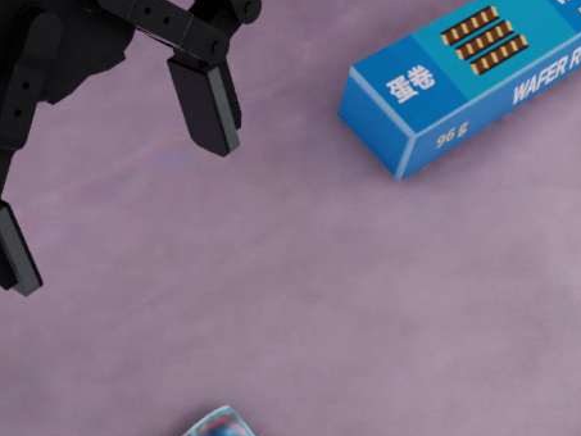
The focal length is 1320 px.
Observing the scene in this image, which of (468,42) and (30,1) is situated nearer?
(30,1)

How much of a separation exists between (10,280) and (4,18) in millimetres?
91

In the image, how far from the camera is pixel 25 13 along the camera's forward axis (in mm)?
405

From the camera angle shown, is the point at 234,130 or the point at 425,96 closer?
the point at 234,130

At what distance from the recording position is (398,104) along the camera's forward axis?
0.69 meters

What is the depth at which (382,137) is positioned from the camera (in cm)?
70.9

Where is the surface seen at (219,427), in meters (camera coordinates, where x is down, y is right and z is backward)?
(0.096, -0.032, -0.604)

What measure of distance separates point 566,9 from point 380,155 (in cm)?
13.9

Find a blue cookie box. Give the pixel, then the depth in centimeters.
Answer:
(549,16), 74.2 centimeters

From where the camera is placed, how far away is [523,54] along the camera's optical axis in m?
0.72

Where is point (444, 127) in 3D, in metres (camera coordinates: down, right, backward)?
(-0.048, 0.082, -0.701)

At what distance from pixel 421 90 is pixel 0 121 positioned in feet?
1.10

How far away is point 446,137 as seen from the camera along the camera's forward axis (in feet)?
2.35

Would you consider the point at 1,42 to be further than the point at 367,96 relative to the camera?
No

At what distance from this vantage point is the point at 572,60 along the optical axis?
0.76 metres

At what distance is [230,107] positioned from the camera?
0.49m

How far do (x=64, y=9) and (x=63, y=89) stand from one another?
27mm

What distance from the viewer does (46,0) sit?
1.352 ft
